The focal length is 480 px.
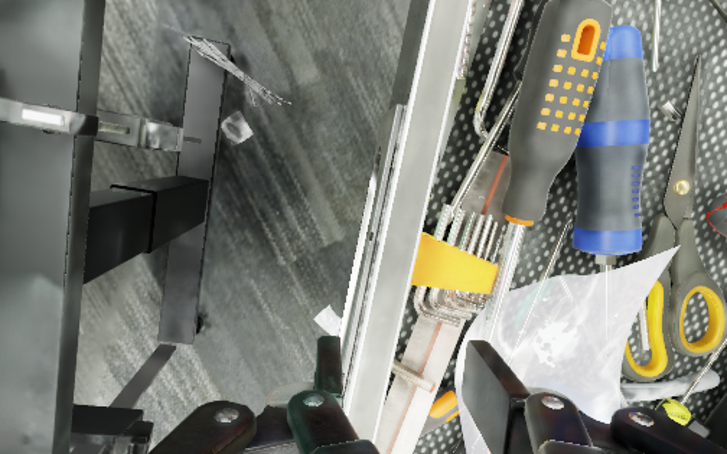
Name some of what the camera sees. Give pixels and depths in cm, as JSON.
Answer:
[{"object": "open drawer", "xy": [395, 201], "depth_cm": 21.2}]

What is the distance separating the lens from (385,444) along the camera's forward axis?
269 mm

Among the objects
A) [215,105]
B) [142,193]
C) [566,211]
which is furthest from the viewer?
[215,105]

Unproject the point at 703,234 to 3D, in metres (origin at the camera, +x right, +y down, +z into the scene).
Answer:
(0.206, 0.005, 0.289)

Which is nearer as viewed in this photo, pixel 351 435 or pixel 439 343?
pixel 351 435

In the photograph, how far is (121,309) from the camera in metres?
1.01

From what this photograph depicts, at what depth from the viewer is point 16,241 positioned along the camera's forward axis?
280 mm

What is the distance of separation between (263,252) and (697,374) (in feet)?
2.76

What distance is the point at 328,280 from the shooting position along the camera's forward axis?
1.04m

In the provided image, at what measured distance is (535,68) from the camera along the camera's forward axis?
0.22 m

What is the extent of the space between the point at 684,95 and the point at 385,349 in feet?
0.74

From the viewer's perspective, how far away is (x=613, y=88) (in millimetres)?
241

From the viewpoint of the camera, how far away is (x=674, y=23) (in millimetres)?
270

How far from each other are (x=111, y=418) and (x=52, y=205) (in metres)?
0.18

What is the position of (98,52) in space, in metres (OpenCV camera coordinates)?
(-0.158, -0.104, 0.289)

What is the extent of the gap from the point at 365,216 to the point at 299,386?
0.505ft

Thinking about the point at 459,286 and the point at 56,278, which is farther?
the point at 56,278

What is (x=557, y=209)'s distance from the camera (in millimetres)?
279
